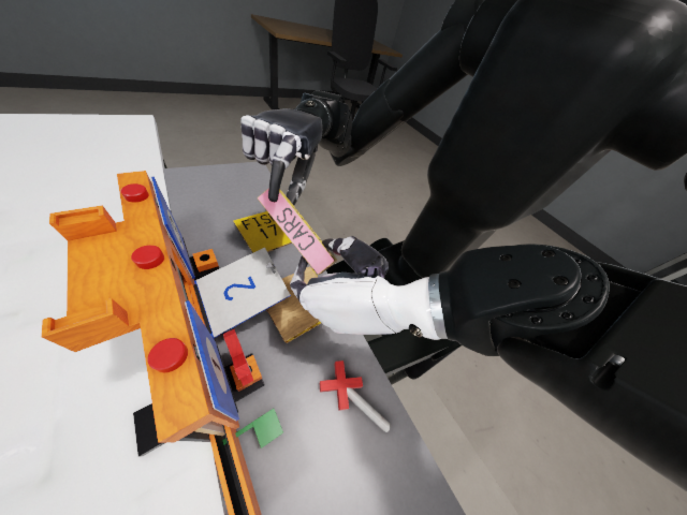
Out of the cross @ 347,393 and the panel @ 186,354, which is closer in?
the panel
depth of the point at 91,303
A rough figure will do.
20 cm
Is the separation between the point at 436,335 and the camera under 9 cm?
no
Find the distance between the point at 107,236 and the camera. A rough figure will do.
24 cm
Quick one: depth of the point at 482,193? A rough figure will do.
34 cm
